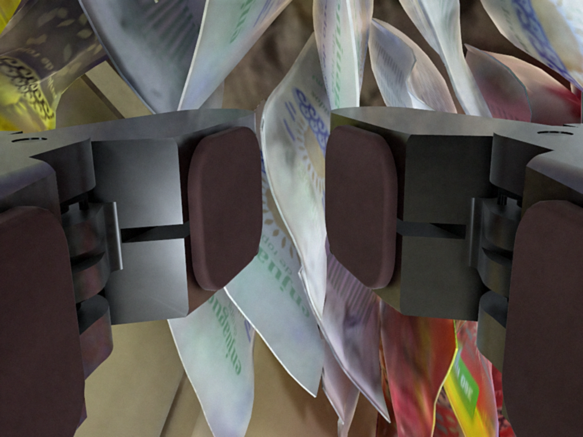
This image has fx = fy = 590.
Is the gap between the camera and the point at x=415, y=102 smaller than 30 centimeters? Write 1 for yes and 0 for no. Answer: 1
Give me the depth of the point at x=33, y=262. Answer: 6.2 centimeters
What's the camera's distance to the point at x=57, y=400? Answer: 6.8 centimeters
how far away is the point at x=496, y=263 from the camera in this shot Answer: 9.0 centimeters
Is the camera more than 20 centimeters away from the point at x=570, y=112? Write 1 for yes and 0 for no. Answer: 1
Identify whichever of the point at x=48, y=233 and the point at x=508, y=91 lies farther from the camera. Answer: The point at x=508, y=91
